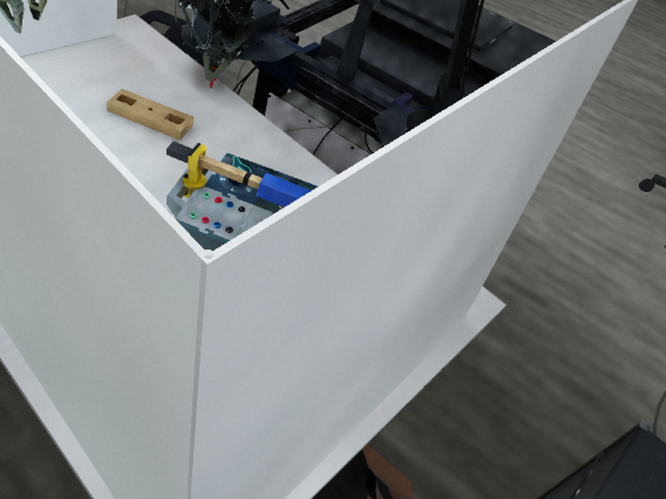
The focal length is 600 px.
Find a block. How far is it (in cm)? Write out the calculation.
Position in the image: (128, 101)
Edges: (111, 98), (189, 129)
Apparent size = sqrt((189 - 111)^2 + (129 - 98)^2) = 84 px
Real size ≈ 19.5 cm
Depth = focal length * real size / apparent size = 600 * 19.5 / 84 = 139.3 cm
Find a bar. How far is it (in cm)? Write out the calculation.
Position in the image: (249, 180)
Edges: (198, 159), (258, 183)
Apparent size = sqrt((258 - 198)^2 + (183 - 159)^2) = 65 px
Real size ≈ 11.8 cm
Depth = focal length * real size / apparent size = 600 * 11.8 / 65 = 108.9 cm
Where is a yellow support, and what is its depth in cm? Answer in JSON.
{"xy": [191, 180], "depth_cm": 110.9}
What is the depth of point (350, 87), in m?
1.392
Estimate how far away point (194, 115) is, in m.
1.408
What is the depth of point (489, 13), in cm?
172.9
